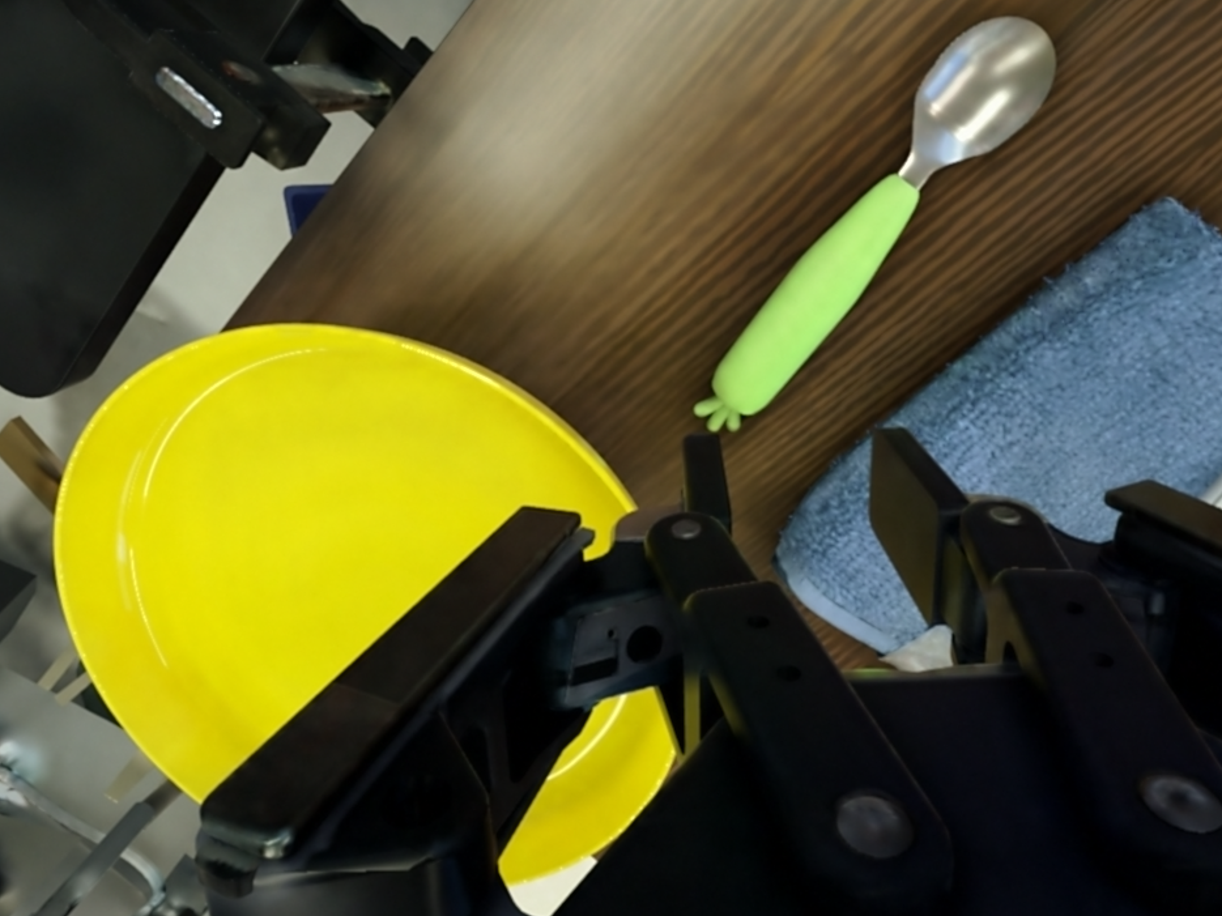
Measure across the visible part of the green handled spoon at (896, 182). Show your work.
Actual size ~ 13.8 cm
Opposite edges: (712, 382), (1040, 27)
Size in pixels = sqrt((1040 - 712)**2 + (382 - 27)**2) = 483 px
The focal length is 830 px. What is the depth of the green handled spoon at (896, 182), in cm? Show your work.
Depth = focal length * actual size / size in pixels = 830 * 13.8 / 483 = 23.7 cm
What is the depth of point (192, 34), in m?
0.21
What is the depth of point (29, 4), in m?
0.24
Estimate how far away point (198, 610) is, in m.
0.26
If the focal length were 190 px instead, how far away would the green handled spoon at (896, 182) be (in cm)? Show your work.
Depth = focal length * actual size / size in pixels = 190 * 13.8 / 483 = 5.4 cm
